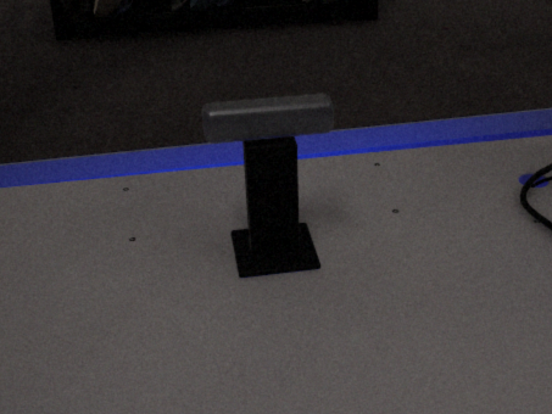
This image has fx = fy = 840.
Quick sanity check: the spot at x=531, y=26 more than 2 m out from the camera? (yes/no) No
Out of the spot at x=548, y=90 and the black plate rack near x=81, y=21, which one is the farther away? The black plate rack near x=81, y=21
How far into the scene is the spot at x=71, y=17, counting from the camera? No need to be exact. 1.04 m
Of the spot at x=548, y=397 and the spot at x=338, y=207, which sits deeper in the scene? The spot at x=338, y=207
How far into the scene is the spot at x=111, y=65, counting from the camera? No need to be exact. 0.97 m
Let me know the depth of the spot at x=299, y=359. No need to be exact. 0.53 m
